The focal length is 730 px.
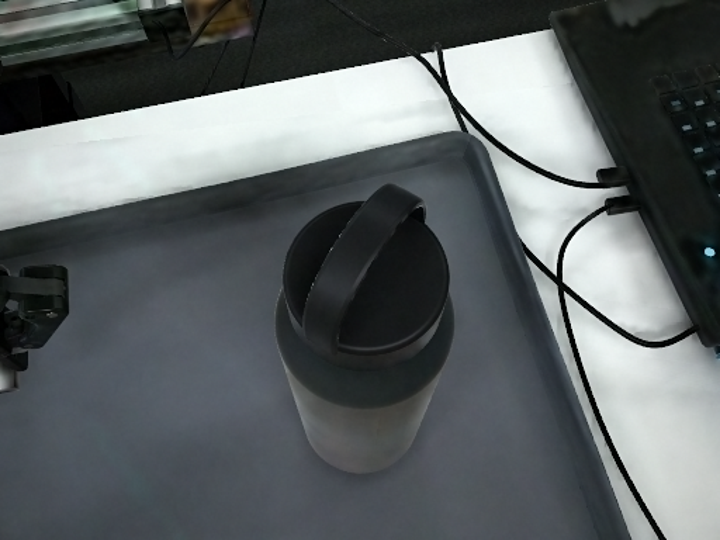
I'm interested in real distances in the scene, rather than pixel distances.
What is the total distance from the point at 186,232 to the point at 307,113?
0.14 meters

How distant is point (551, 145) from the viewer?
0.57m

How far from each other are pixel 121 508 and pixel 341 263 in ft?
1.02

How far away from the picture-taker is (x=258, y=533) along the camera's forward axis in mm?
451

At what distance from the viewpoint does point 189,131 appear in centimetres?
57.0

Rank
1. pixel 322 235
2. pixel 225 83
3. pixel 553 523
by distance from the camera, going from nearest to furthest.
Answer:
pixel 322 235 → pixel 553 523 → pixel 225 83

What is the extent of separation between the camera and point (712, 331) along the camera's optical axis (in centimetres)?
48.1

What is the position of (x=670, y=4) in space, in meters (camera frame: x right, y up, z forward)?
(0.256, 0.219, 0.601)

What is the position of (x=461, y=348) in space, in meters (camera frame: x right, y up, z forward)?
(0.070, -0.053, 0.499)

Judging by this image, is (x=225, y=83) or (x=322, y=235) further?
(x=225, y=83)

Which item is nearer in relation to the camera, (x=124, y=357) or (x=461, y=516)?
(x=461, y=516)

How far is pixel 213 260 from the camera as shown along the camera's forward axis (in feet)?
1.72

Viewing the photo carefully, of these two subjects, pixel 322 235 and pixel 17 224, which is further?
pixel 17 224

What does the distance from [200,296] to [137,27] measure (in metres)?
0.29

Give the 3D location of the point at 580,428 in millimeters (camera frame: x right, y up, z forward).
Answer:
(139, -100, 461)

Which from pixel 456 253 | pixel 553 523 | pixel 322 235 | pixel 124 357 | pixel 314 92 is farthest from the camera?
pixel 314 92

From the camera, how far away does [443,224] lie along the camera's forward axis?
0.54m

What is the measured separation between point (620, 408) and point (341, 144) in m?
0.28

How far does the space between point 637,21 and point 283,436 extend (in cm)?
43.3

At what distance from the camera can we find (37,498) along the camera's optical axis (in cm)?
45.9

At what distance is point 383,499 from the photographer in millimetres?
460

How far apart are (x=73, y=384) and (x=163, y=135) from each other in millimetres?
203

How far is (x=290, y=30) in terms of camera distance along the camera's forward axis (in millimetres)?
1568
